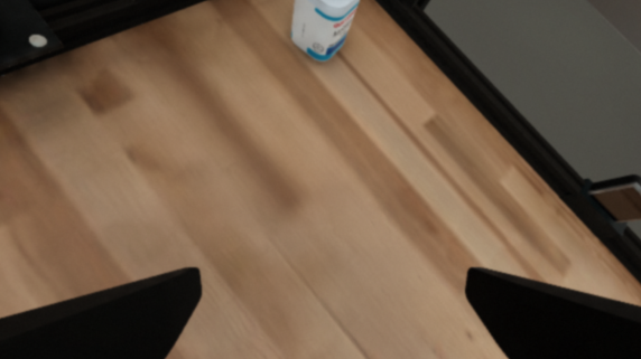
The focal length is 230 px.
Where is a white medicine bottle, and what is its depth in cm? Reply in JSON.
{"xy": [318, 12], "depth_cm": 19.1}
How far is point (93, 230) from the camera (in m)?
0.160
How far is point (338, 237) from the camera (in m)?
0.196
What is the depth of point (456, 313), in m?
0.200
